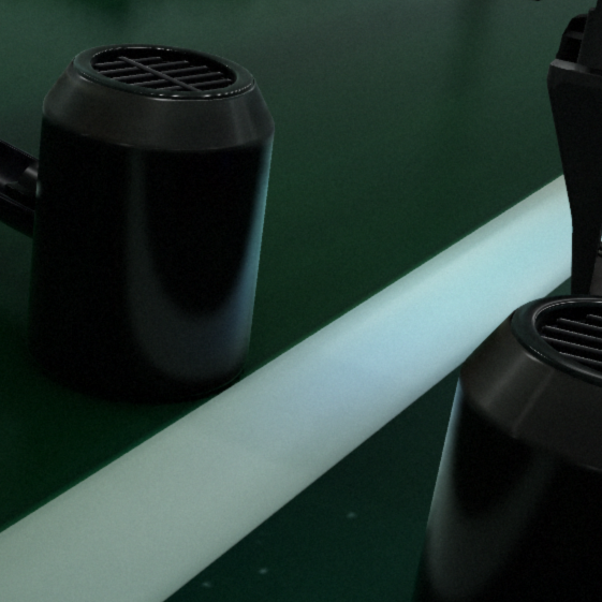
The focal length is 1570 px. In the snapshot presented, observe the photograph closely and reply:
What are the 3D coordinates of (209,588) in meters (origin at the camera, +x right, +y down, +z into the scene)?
(-0.024, 0.074, 0.404)

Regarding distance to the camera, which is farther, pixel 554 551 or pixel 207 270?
pixel 207 270

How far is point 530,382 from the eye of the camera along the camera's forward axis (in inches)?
12.41

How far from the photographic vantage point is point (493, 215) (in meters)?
0.704

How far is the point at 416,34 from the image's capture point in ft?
3.264

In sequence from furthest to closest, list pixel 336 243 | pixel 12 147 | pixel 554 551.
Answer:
pixel 336 243 → pixel 12 147 → pixel 554 551

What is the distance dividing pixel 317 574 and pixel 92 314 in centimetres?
12.1

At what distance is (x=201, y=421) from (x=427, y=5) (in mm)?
648

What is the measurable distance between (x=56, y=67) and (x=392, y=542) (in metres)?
0.463

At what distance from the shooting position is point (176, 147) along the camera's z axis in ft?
1.528

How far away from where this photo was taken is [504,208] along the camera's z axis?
71.4 cm

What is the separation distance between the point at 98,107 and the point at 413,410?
14.1 cm

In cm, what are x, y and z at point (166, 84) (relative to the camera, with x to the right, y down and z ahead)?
(-4.2, -6.8, 48.9)

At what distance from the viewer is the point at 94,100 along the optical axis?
470mm

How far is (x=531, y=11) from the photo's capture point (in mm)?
1102

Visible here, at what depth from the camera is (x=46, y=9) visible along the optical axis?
935 mm

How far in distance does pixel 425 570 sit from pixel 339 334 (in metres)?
0.217

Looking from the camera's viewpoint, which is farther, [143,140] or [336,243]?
[336,243]

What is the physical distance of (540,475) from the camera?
1.016 ft

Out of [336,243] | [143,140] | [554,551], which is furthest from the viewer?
[336,243]

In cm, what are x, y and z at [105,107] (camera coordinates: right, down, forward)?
(-5.8, -5.8, 46.8)

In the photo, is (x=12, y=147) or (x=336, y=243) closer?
(x=12, y=147)

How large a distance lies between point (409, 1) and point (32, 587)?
75.4 cm
